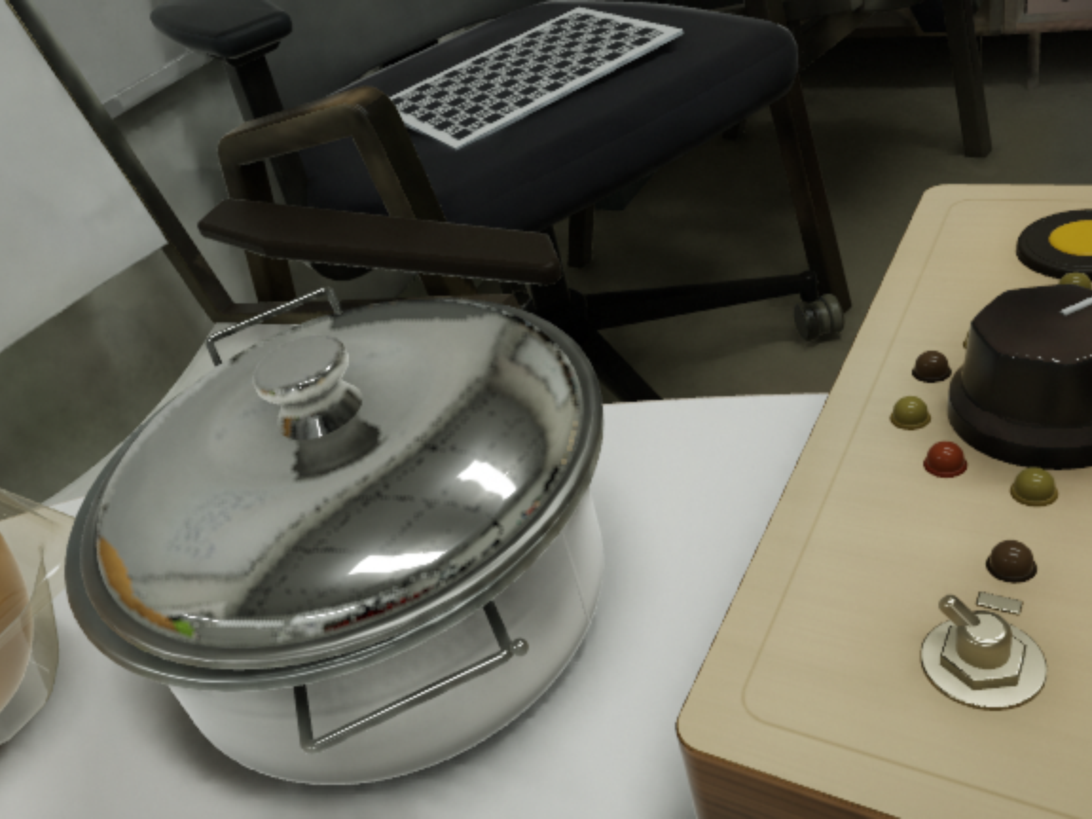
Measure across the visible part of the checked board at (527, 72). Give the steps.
Real span: about 29.5 cm
Opposite edges: (412, 128), (638, 20)
Apparent span = sqrt((638 - 412)^2 + (128 - 20)^2) = 250 px
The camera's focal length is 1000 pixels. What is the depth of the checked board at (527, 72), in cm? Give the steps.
Depth = focal length * real span / apparent span = 1000 * 29.5 / 250 = 118.0 cm
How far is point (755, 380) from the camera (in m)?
1.400
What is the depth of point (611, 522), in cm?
20.2
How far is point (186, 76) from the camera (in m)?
1.263
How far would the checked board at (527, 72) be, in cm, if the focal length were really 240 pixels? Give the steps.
Depth = focal length * real span / apparent span = 240 * 29.5 / 250 = 28.3 cm
